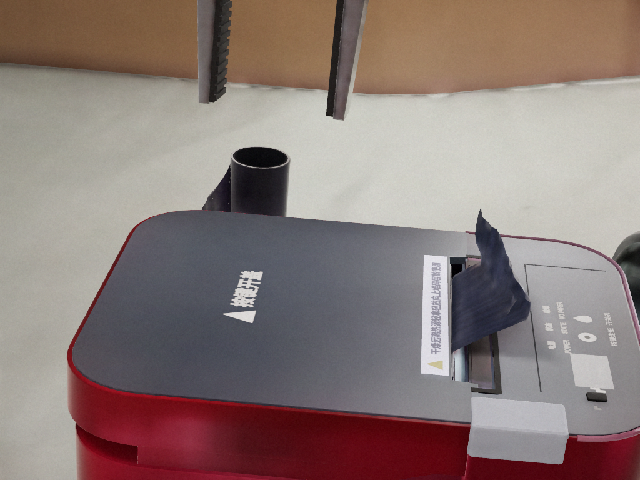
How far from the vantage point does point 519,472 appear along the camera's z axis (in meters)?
0.34

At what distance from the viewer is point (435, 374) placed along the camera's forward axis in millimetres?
361

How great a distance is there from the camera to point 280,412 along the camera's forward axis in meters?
0.34

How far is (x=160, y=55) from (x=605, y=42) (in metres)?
0.30

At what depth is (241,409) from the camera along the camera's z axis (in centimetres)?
34.3

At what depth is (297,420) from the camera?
0.34 meters

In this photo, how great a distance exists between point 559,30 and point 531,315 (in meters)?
0.53

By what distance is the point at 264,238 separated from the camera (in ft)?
1.42

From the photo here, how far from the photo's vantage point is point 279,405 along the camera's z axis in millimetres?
343

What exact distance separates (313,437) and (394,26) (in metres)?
0.54

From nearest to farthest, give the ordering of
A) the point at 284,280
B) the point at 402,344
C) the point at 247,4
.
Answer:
the point at 402,344, the point at 284,280, the point at 247,4

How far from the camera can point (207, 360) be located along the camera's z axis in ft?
1.18

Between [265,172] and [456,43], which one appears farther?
[456,43]

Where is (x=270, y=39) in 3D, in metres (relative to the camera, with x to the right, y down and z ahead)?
(-0.032, -0.129, 0.857)

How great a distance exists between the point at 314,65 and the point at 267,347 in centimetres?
51.3

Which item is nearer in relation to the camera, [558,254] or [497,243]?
[497,243]

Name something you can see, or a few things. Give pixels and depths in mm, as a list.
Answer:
- dark paper strip (495,308): 381 mm

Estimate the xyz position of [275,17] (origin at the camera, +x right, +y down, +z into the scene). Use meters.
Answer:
(-0.029, -0.143, 0.850)
